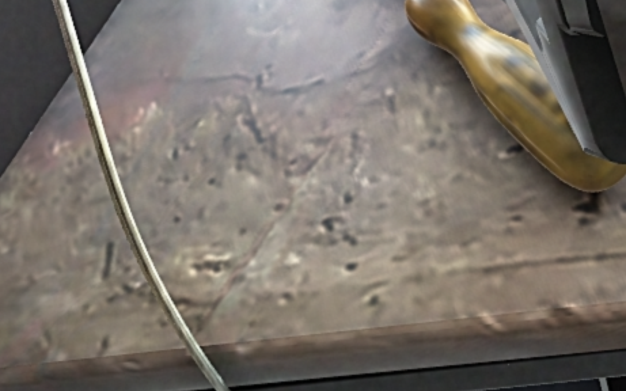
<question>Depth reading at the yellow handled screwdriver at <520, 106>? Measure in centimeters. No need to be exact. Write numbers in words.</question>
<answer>twenty-three centimetres</answer>
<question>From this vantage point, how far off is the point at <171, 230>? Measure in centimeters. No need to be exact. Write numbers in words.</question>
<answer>twenty-six centimetres</answer>
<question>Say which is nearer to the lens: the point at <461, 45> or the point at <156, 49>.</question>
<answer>the point at <461, 45></answer>
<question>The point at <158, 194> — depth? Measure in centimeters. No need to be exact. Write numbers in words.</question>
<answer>twenty-seven centimetres</answer>
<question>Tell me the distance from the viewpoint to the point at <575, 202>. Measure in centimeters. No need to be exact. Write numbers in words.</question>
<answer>twenty-three centimetres</answer>
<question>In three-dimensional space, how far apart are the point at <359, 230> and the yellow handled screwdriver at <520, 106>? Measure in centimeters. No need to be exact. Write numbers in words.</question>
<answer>six centimetres</answer>
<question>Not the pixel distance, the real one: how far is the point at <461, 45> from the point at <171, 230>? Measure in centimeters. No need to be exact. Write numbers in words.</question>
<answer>eleven centimetres</answer>
